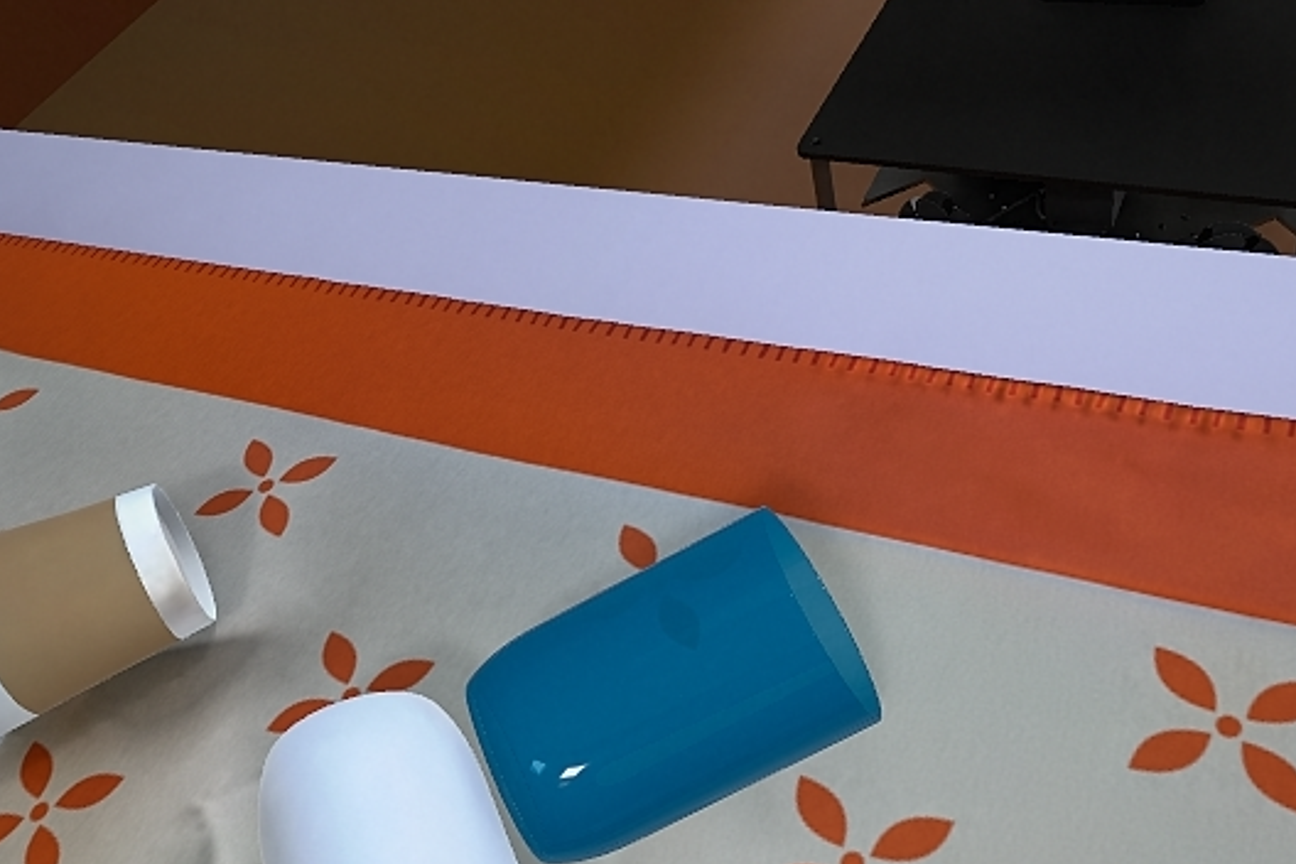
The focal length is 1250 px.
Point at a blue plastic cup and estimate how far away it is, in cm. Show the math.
Pixel: (651, 710)
Edge pixels: (493, 778), (836, 606)
Apparent span = √((836 - 493)² + (778 - 606)²) = 384 px
Physical span ≈ 10.2 cm
Depth = focal length · physical span / apparent span = 1250 · 10.2 / 384 = 33.2 cm
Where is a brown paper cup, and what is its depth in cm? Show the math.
Pixel: (146, 578)
Edge pixels: (13, 528), (92, 686)
Apparent span = √((92 - 13)² + (686 - 528)²) = 177 px
Physical span ≈ 6.0 cm
Depth = focal length · physical span / apparent span = 1250 · 6.0 / 177 = 42.4 cm
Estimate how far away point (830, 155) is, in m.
1.258
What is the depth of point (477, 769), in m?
0.355
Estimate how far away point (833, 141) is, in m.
1.271
